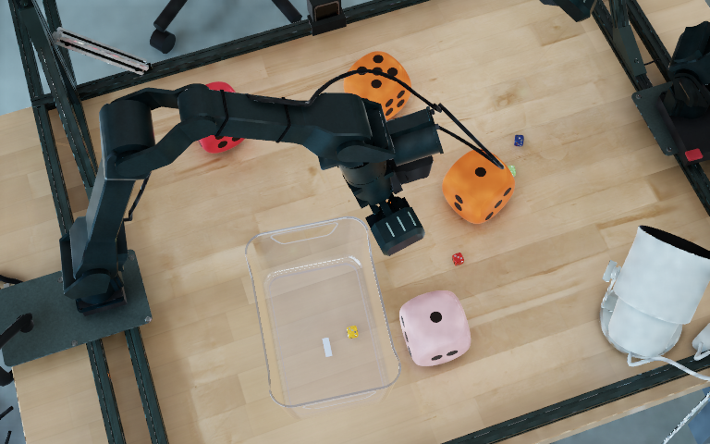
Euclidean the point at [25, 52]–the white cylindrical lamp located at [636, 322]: 1.06 m
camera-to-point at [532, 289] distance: 1.43 m
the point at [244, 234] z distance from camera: 1.49 m
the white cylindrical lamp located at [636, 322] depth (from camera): 1.29 m
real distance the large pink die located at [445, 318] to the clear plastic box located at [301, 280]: 0.23 m
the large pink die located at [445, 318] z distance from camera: 1.33 m
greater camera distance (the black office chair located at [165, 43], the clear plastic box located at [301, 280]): the black office chair
